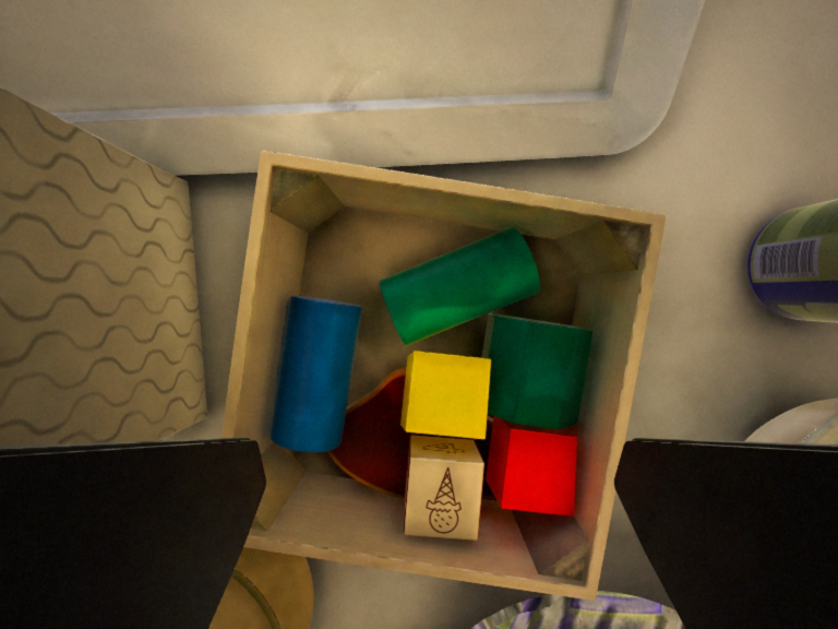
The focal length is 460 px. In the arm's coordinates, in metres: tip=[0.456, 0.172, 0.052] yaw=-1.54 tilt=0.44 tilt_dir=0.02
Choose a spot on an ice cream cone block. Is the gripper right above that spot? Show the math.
Ice cream cone block: at (429, 495)
Where the gripper would land: (429, 380)
Offset right in the image ≈ 0.000 m
Offset up in the image ≈ -0.041 m
Image right, in the arm's axes = (cos(yaw), sin(yaw)) = (cos(-1.54), sin(-1.54)) = (0.031, -1.000)
Image up, in the arm's axes = (-sin(yaw), cos(yaw)) = (1.000, 0.031)
Move = offset right × image right + offset up × image up = 0.000 × (0.031, -1.000) + (-0.041) × (1.000, 0.031) = (-0.041, -0.001) m
Target = tip + move = (0.456, 0.172) + (-0.041, -0.001) = (0.415, 0.171) m
Length of the move = √((-0.041)² + (-0.001)²) = 0.041 m
Lined up (within 0.02 m)? 0.041 ≥ 0.02, so no
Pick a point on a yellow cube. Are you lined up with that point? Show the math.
Yellow cube: at (457, 388)
Where the gripper would land: (429, 380)
Offset right in the image ≈ 0.011 m
Offset up in the image ≈ -0.003 m
Image right, in the arm's axes = (cos(yaw), sin(yaw)) = (cos(-1.54), sin(-1.54)) = (0.031, -1.000)
Image up, in the arm's axes = (-sin(yaw), cos(yaw)) = (1.000, 0.031)
Move = offset right × image right + offset up × image up = 0.011 × (0.031, -1.000) + (-0.003) × (1.000, 0.031) = (-0.003, -0.011) m
Target = tip + move = (0.456, 0.172) + (-0.003, -0.011) = (0.453, 0.161) m
Length of the move = √((-0.003)² + (-0.011)²) = 0.011 m
Lined up (within 0.02 m)? 0.011 < 0.02, so yes
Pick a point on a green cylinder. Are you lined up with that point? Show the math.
Green cylinder: at (419, 300)
Where the gripper would land: (429, 380)
Offset right in the image ≈ -0.003 m
Offset up in the image ≈ 0.028 m
Image right, in the arm's axes = (cos(yaw), sin(yaw)) = (cos(-1.54), sin(-1.54)) = (0.031, -1.000)
Image up, in the arm's axes = (-sin(yaw), cos(yaw)) = (1.000, 0.031)
Move = offset right × image right + offset up × image up = -0.003 × (0.031, -1.000) + 0.028 × (1.000, 0.031) = (0.028, 0.004) m
Target = tip + move = (0.456, 0.172) + (0.028, 0.004) = (0.484, 0.176) m
Length of the move = √(0.028² + 0.004²) = 0.028 m
Lined up (within 0.02 m)? 0.028 ≥ 0.02, so no
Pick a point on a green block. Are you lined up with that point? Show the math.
Green block: at (518, 357)
Where the gripper would land: (429, 380)
Offset right in the image ≈ 0.033 m
Offset up in the image ≈ 0.008 m
Image right, in the arm's axes = (cos(yaw), sin(yaw)) = (cos(-1.54), sin(-1.54)) = (0.031, -1.000)
Image up, in the arm's axes = (-sin(yaw), cos(yaw)) = (1.000, 0.031)
Move = offset right × image right + offset up × image up = 0.033 × (0.031, -1.000) + 0.008 × (1.000, 0.031) = (0.009, -0.033) m
Target = tip + move = (0.456, 0.172) + (0.009, -0.033) = (0.465, 0.139) m
Length of the move = √(0.009² + (-0.033)²) = 0.034 m
Lined up (within 0.02 m)? 0.034 ≥ 0.02, so no
